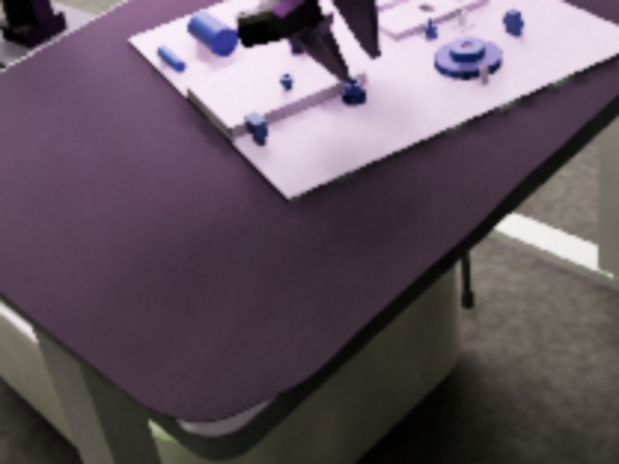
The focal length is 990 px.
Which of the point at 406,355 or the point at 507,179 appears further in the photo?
the point at 406,355

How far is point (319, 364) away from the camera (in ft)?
2.321

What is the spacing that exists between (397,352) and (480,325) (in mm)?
339

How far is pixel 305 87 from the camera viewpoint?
95.3 centimetres

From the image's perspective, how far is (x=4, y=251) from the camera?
0.846m

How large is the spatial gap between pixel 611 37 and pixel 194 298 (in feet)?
1.599

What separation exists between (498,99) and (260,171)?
225 millimetres

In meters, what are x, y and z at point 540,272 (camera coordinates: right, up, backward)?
(0.429, -0.071, -1.991)

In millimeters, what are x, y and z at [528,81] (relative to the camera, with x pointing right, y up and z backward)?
(197, 139, -937)

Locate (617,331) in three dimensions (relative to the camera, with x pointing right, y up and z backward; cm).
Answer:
(52.5, -16.7, -185.6)

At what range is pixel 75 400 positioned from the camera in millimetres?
972

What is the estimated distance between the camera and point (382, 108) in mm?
933

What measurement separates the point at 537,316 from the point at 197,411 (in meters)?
1.308

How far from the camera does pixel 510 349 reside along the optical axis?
1.849 metres

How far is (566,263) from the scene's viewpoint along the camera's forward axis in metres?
1.980

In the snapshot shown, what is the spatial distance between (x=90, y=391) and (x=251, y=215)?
24.0 centimetres

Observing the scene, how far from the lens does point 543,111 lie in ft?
2.986

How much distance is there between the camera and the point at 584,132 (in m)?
0.895

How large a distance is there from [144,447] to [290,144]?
35.1 centimetres
